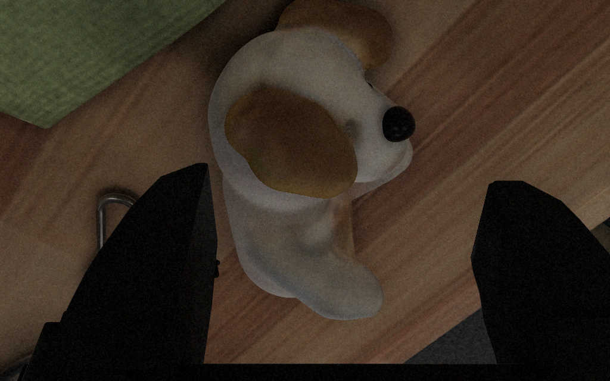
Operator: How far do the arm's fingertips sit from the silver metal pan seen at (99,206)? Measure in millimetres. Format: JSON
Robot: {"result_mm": 77}
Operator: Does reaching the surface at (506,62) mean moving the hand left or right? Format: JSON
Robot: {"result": "right"}
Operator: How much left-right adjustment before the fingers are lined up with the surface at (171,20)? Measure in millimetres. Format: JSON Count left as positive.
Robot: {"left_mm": 35}
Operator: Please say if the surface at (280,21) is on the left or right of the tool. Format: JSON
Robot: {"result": "left"}
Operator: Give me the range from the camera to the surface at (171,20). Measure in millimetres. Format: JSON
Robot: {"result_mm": 126}
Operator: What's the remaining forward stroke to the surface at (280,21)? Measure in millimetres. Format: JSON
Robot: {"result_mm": 31}
